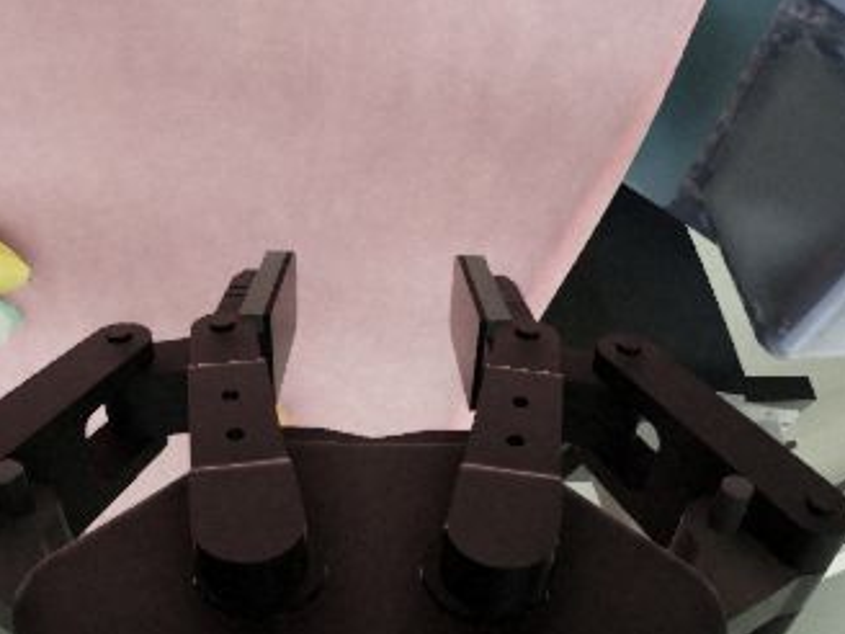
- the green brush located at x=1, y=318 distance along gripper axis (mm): 189
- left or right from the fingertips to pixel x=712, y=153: right
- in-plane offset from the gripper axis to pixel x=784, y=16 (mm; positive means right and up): [305, 87]
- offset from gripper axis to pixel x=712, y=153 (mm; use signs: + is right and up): [287, -35]
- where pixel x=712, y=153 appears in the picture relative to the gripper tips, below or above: above
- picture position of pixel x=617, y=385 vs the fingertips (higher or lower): lower
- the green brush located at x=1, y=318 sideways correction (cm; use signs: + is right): -25
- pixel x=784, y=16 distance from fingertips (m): 0.43
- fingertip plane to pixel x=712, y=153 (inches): 14
